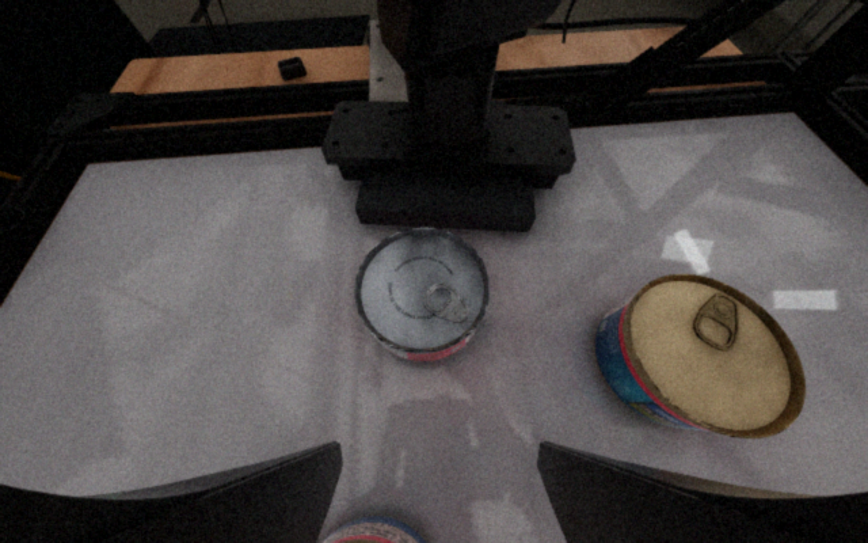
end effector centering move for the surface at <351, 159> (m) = 0.07 to the left, 0.11 up
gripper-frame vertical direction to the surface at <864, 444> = down
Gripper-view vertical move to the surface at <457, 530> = down
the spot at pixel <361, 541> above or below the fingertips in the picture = below
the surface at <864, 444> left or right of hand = right
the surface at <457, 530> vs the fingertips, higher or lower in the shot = lower
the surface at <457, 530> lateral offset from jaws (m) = 0.01 to the right
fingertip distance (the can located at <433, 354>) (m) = 0.07
